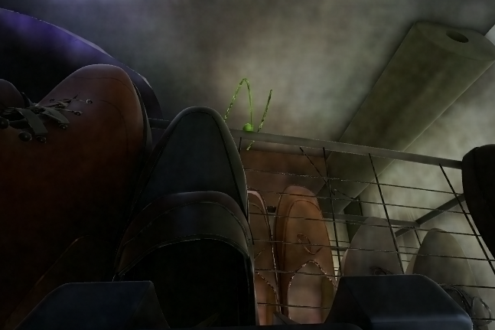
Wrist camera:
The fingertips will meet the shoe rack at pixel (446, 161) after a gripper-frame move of 28.7 centimeters to the right, 3.2 centimeters up and 20.6 centimeters forward.
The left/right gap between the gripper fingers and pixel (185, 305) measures 4.3 centimeters to the left.
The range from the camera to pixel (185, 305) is 17.0 centimeters.
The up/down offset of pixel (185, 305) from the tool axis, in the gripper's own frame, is 1.6 centimeters down.
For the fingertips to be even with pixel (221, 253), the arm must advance 5.7 centimeters.
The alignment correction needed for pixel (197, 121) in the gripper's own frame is 4.8 centimeters to the left and 10.0 centimeters up.
